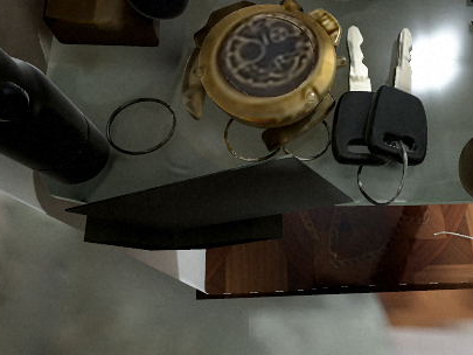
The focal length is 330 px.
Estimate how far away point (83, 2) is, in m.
0.119
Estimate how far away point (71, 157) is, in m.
0.097
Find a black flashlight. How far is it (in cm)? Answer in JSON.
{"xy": [33, 123], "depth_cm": 7.9}
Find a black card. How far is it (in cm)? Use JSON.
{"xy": [278, 182], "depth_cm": 9.0}
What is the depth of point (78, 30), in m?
0.121
